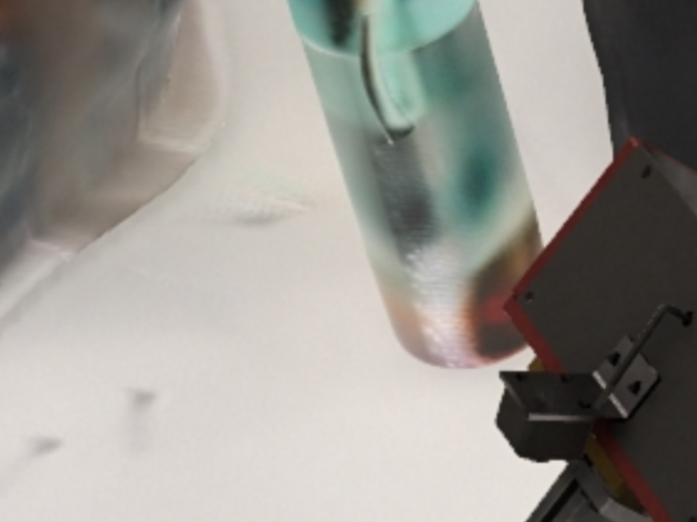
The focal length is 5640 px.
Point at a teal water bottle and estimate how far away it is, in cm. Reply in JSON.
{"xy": [448, 312], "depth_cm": 227.0}
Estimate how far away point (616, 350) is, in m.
1.826
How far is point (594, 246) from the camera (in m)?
1.858
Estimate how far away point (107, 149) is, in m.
2.422
